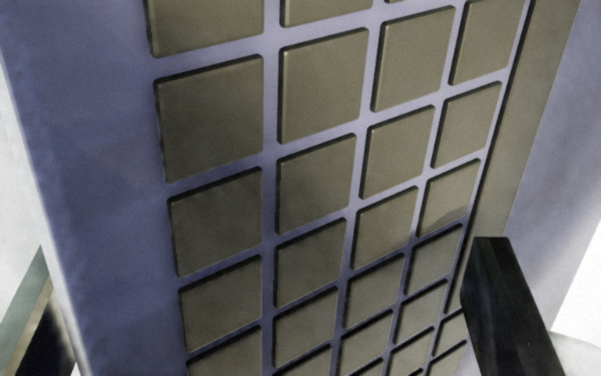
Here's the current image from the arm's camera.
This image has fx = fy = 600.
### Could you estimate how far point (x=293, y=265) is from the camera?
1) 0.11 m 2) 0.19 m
1

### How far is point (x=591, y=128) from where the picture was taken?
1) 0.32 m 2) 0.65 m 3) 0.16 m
3

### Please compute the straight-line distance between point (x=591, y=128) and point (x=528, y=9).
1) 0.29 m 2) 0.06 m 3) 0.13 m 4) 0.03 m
2

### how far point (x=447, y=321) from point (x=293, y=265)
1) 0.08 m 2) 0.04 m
1

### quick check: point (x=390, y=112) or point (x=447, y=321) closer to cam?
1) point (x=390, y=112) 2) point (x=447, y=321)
1

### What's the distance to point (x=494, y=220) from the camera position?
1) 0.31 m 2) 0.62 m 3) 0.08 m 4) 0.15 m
4

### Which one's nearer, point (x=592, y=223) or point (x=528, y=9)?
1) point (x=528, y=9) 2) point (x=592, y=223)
1

